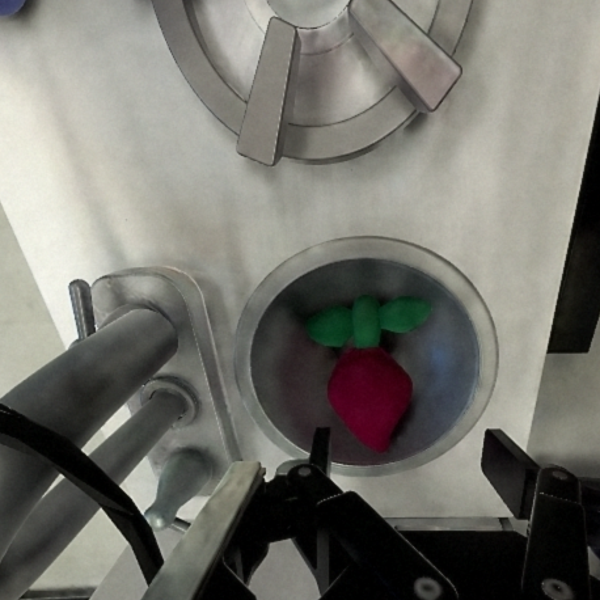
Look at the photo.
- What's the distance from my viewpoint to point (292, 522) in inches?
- 3.9 inches.
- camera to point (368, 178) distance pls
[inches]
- 7.4 inches.
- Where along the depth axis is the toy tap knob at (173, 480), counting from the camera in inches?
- 7.8 inches.
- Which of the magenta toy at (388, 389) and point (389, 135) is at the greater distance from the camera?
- The magenta toy at (388, 389).
